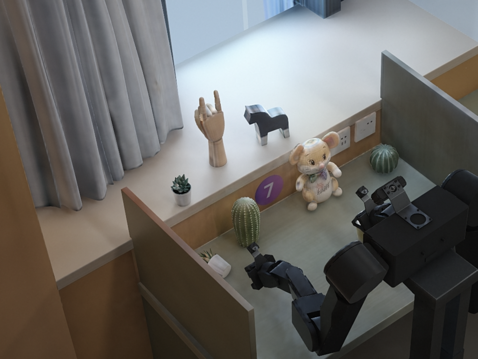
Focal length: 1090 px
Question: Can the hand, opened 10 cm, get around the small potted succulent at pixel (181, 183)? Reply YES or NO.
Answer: YES

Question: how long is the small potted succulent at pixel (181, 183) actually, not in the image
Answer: roughly 10 cm

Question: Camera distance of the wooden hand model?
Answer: roughly 340 cm

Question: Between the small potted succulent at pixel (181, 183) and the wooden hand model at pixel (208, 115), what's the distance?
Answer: roughly 23 cm

